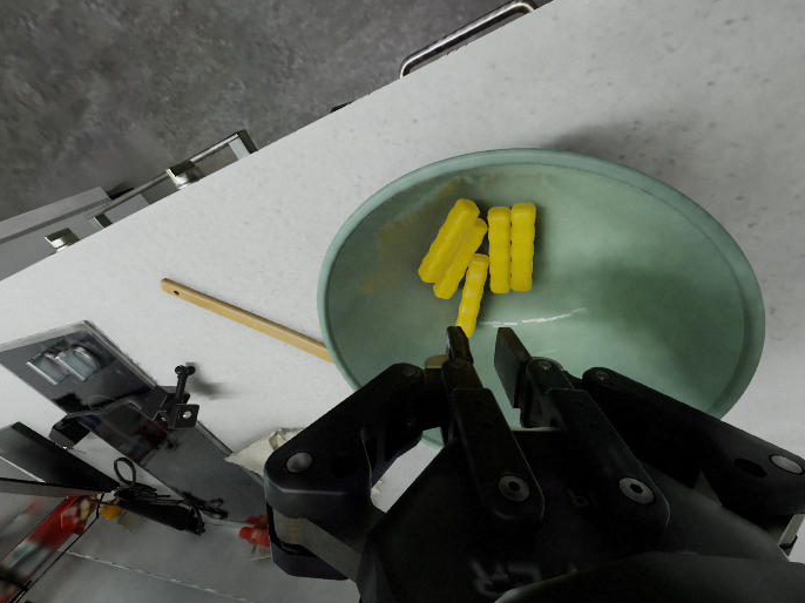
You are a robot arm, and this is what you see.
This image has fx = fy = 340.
how much do we shift the wrist sideways to center the fingers on point (x=447, y=97)
Give it in millimeters. Answer: left 13
how far is the hand from point (x=454, y=275) at the finger tips
Give it in millimeters. Answer: 45
Calculate the end-effector-frame translation, excluding approach, that aligns the gripper with point (x=799, y=535). Give it in millimeters. Answer: right 296, down 212
What's the remaining forward stroke to point (x=799, y=535), in millimeters? Answer: 53
